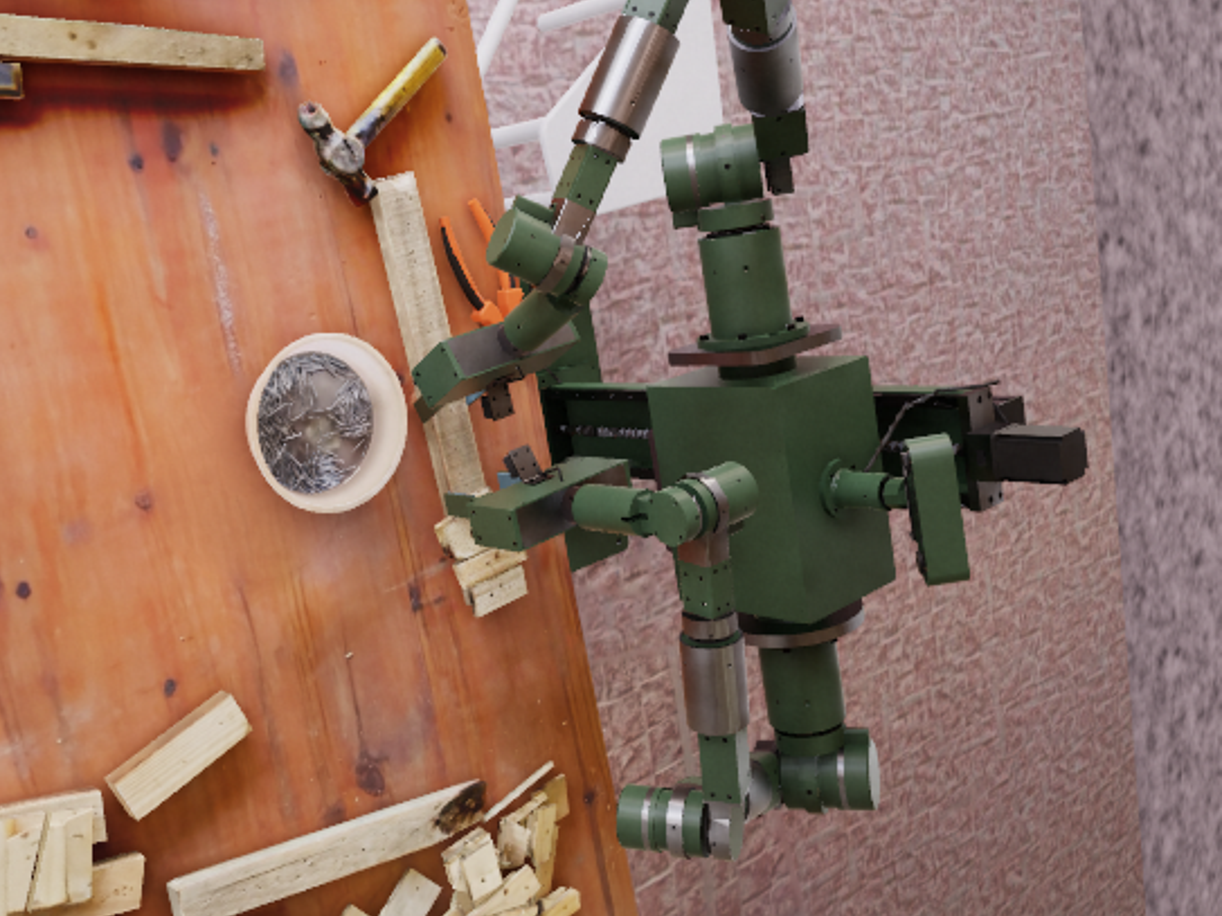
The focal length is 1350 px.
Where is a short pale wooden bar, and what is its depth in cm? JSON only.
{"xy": [203, 743], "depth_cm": 126.1}
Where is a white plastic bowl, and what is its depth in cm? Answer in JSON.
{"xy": [347, 489], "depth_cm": 135.1}
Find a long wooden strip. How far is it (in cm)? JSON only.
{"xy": [417, 322], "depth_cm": 139.3}
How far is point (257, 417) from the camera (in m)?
1.301
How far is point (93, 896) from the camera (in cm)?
120.1
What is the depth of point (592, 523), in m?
1.256
